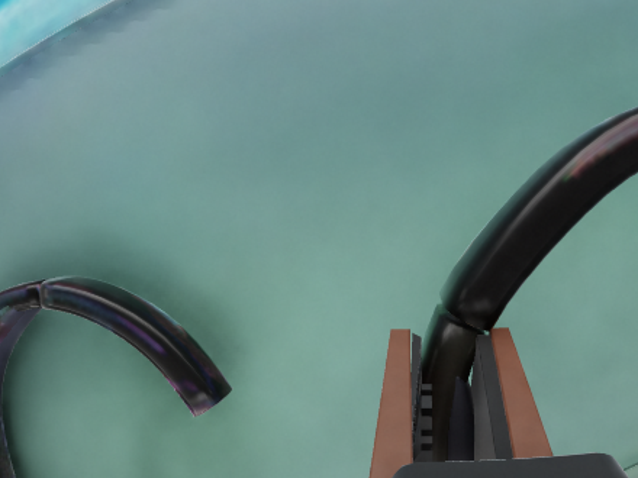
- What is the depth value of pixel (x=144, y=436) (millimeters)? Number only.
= 237
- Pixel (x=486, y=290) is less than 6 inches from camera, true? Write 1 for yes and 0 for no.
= 1
